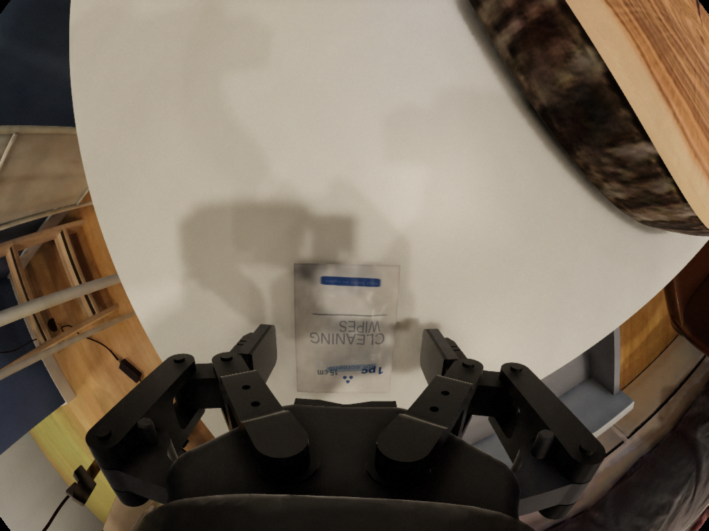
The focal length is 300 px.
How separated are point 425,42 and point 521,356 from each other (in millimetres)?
204

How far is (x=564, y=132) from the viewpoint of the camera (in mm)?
128

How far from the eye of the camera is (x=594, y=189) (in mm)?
150

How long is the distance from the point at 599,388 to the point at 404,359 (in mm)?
365

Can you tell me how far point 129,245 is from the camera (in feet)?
0.52

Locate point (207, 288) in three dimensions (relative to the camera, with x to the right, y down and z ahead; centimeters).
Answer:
(-8.8, 1.4, 16.3)

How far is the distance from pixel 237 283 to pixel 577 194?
0.22 meters

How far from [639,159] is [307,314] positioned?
20.0cm

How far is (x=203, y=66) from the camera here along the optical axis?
5.46 inches

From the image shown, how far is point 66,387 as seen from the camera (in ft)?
3.38

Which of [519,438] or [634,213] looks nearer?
[519,438]

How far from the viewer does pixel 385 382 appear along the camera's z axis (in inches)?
6.77

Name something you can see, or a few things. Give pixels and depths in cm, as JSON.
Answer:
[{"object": "small cleaning wipe sachet", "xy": [342, 313], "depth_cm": 16.3}]

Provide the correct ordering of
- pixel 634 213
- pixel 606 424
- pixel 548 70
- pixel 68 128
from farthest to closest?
pixel 68 128 → pixel 606 424 → pixel 634 213 → pixel 548 70

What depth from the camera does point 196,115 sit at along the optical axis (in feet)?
0.47

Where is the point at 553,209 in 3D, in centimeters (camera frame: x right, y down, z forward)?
(12.2, -3.5, 15.3)

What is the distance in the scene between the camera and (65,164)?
1.663ft

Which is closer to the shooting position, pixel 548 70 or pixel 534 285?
pixel 548 70
